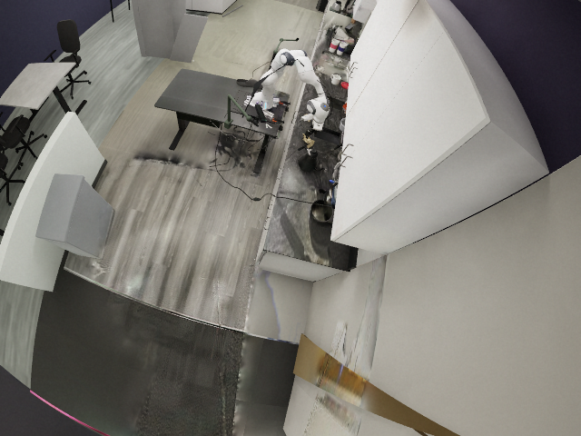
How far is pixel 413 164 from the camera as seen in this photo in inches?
27.31

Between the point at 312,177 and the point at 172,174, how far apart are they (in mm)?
1612

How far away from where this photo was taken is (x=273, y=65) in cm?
171.9

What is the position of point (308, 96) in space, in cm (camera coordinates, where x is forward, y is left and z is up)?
(225.8, -16.8, 115.2)

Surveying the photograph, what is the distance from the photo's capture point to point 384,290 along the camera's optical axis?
1247 mm

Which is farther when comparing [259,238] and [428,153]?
[259,238]

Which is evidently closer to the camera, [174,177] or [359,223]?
[359,223]

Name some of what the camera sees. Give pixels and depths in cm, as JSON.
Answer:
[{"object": "black gooseneck kettle", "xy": [311, 163], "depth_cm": 186.3}]

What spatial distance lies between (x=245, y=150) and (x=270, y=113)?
2.685ft

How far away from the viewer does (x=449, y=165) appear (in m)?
0.589

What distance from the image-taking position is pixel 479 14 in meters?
0.738

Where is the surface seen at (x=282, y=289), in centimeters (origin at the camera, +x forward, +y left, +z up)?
(245.2, 7.6, -69.7)

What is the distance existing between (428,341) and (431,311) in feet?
0.391

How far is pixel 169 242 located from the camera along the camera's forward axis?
2.346m

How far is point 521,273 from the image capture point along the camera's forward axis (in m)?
0.509

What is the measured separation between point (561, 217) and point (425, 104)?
1.741 feet

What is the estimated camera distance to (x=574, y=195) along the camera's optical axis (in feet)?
1.210

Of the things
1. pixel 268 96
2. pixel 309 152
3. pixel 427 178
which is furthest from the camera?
pixel 268 96
